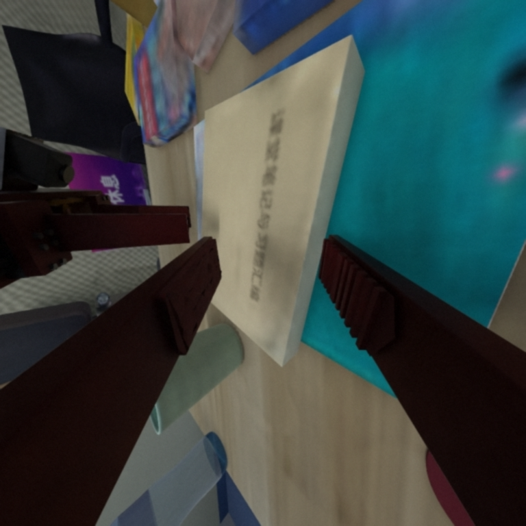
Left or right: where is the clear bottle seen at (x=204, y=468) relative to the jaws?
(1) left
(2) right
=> 1
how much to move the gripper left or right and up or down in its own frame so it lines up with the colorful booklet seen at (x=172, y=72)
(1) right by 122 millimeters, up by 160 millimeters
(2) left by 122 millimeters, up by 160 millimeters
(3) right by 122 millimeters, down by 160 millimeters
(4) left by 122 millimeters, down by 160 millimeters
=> 2
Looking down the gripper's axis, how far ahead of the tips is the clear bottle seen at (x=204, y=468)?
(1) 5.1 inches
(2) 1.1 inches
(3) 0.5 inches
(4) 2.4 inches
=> 2
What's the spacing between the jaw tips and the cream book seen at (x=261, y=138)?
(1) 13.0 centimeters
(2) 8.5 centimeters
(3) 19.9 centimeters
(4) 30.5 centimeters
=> 2
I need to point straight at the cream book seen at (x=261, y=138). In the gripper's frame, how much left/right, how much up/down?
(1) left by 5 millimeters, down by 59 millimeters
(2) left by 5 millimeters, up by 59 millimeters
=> 2
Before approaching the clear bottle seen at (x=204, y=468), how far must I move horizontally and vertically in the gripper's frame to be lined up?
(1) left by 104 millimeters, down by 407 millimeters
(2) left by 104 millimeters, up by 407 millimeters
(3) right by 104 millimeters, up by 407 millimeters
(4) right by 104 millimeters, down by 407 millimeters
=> 1
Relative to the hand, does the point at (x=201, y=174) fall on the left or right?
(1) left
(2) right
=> 1
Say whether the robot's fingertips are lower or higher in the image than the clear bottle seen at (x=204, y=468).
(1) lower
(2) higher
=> 2
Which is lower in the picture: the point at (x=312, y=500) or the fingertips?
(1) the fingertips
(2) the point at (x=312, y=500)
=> 2
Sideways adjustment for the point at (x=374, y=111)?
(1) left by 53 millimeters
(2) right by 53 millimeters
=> 2
